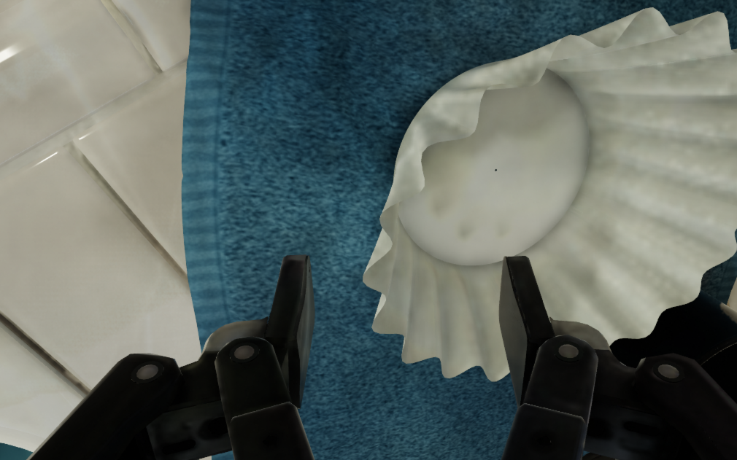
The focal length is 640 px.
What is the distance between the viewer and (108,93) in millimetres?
209

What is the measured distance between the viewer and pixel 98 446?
0.367ft

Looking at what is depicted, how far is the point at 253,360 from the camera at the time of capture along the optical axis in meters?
0.130

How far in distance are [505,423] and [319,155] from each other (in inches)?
7.41

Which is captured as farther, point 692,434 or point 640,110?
point 640,110

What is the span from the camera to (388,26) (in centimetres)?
22.5

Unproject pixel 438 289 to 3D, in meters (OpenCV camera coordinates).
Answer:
(0.029, 0.024, 0.260)

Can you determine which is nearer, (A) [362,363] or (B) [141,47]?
(B) [141,47]

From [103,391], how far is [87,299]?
12.6 cm

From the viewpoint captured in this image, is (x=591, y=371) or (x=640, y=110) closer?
(x=591, y=371)

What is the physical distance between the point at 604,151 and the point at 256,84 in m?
0.145

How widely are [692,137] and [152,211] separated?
0.197 meters

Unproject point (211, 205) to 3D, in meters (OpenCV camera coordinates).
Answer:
(-0.057, -0.009, 0.236)

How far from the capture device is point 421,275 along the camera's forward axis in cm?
25.4

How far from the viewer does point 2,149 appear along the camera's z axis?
207 mm

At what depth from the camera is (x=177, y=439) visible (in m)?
0.130

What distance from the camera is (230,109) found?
0.728ft
